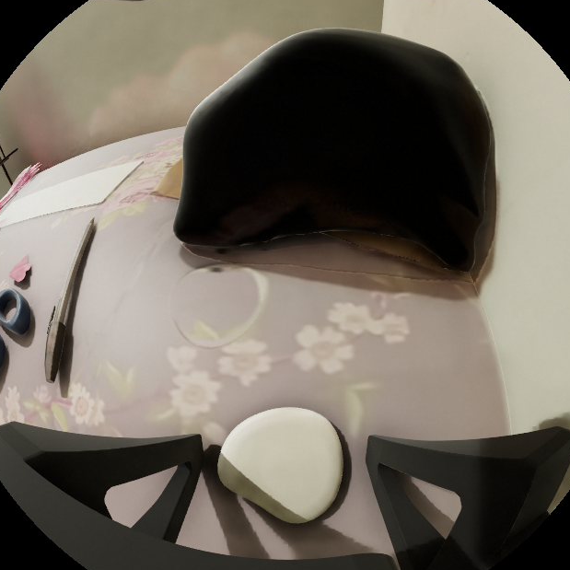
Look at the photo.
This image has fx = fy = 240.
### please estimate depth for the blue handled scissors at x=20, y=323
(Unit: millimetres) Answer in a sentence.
From the lens, the blue handled scissors at x=20, y=323 is about 102mm away.

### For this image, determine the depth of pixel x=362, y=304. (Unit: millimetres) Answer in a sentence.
Pixel x=362, y=304 has a depth from the camera of 129mm.

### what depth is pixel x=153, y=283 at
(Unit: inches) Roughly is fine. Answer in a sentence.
Pixel x=153, y=283 sits 5in from the camera.

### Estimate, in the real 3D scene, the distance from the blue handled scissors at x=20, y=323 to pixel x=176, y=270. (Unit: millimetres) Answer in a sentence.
Measured point to point, the blue handled scissors at x=20, y=323 and pixel x=176, y=270 are 147mm apart.

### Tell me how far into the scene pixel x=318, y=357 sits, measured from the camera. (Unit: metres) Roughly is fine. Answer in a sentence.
The depth of pixel x=318, y=357 is 0.11m.

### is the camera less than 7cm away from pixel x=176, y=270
nope

